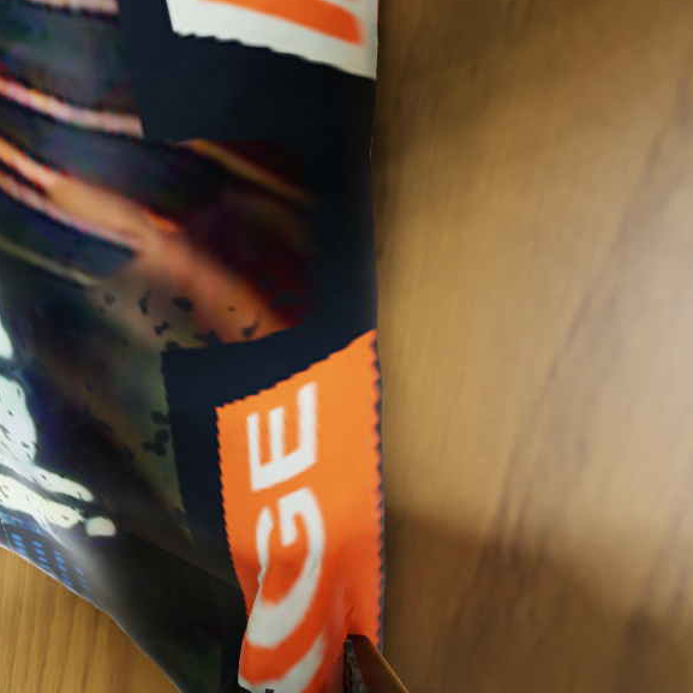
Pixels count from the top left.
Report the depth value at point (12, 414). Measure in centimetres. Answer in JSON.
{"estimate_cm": 8.1}
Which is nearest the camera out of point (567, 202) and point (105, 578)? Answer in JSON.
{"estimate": "point (567, 202)"}
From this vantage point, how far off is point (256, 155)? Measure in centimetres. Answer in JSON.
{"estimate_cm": 5.4}
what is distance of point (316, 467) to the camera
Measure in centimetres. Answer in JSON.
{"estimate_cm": 7.2}
